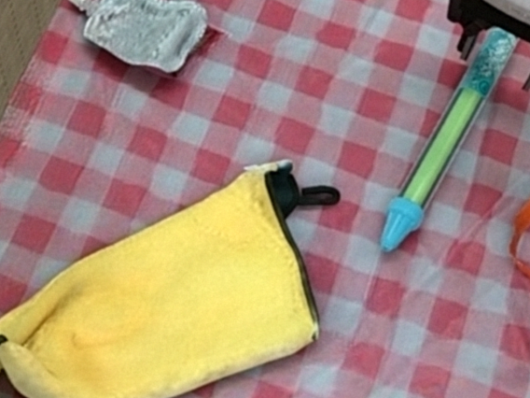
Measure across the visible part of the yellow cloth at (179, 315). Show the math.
Actual size ≈ 14.6 cm
Opposite edges: (134, 234), (216, 380)
Size in the image = √((216 - 134)² + (380 - 234)²) = 167 px
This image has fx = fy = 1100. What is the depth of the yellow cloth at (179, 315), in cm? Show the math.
Depth = focal length × actual size / size in the image = 1100 × 14.6 / 167 = 96.2 cm
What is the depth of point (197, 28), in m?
1.028
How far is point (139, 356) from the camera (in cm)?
88.9
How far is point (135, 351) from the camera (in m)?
0.892
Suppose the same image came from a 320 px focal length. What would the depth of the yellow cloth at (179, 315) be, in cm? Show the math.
Depth = focal length × actual size / size in the image = 320 × 14.6 / 167 = 28.0 cm
